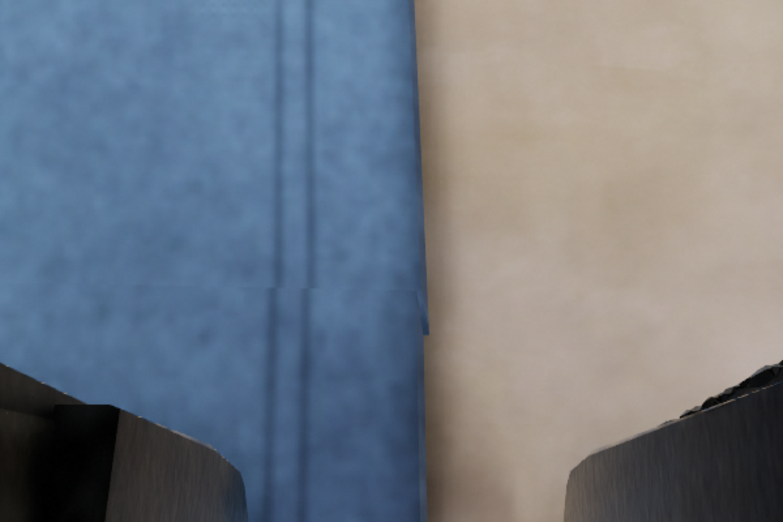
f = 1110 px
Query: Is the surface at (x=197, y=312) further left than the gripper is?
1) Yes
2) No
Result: 1
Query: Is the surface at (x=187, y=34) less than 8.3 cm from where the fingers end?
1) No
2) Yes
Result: 2
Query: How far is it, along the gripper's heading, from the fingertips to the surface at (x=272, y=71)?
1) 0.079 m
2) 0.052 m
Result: 2
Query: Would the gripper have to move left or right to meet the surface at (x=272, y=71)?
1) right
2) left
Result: 2
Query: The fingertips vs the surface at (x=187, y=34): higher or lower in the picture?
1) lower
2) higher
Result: 1
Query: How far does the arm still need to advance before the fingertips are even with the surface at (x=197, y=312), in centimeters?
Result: 2.5 cm
